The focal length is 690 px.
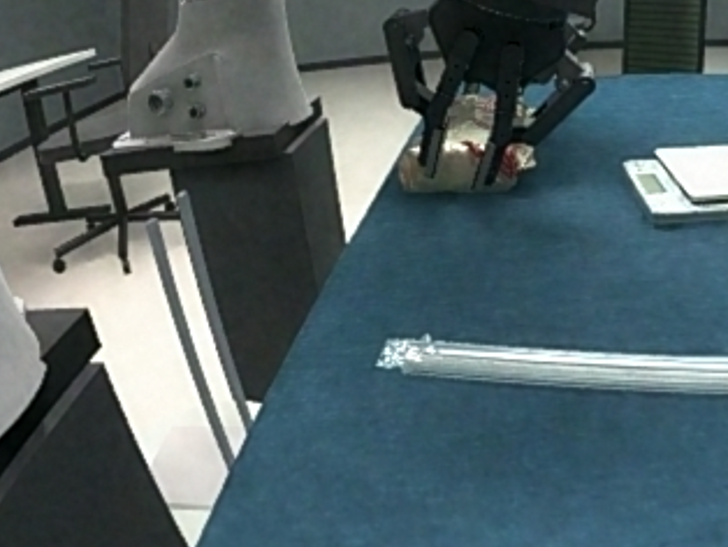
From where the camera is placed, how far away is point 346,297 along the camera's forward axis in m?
0.363

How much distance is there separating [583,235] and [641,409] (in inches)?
6.58

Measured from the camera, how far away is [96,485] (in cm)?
32.5

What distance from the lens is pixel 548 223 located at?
40.9cm

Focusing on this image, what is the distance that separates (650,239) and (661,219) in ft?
0.070

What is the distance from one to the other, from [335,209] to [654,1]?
0.943 metres

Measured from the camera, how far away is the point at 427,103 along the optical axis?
1.356 ft

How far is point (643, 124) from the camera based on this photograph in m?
0.587

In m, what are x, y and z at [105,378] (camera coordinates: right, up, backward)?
(-0.139, -0.054, -0.346)

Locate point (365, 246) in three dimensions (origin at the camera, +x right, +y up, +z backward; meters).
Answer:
(0.001, 0.016, -0.420)

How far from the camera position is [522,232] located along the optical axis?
1.319 feet

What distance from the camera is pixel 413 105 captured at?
0.412 metres

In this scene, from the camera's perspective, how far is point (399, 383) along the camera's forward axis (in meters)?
0.285

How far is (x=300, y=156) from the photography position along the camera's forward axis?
68.6 cm

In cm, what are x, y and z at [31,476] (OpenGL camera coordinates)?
(-15.4, -8.7, -27.8)
